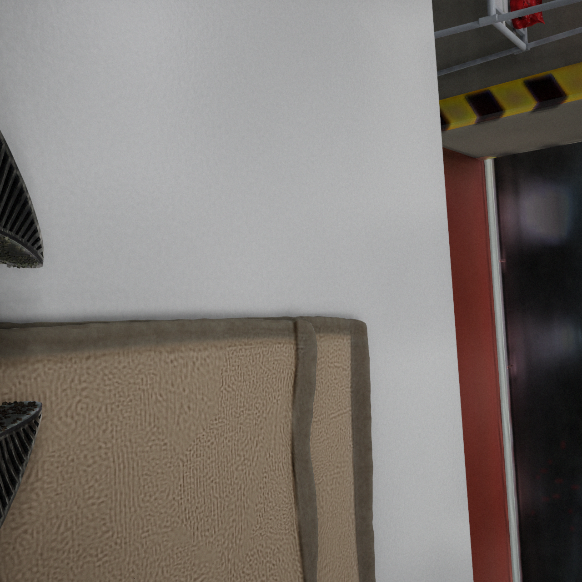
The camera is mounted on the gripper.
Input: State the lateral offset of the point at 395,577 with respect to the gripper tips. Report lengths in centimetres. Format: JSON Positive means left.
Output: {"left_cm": -14.2}
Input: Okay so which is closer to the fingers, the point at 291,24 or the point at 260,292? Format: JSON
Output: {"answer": "point at 260,292"}
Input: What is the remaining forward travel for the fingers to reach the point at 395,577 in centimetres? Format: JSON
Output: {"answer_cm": 24.1}
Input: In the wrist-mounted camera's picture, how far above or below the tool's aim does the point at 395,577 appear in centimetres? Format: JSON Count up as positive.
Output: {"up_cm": -16.8}
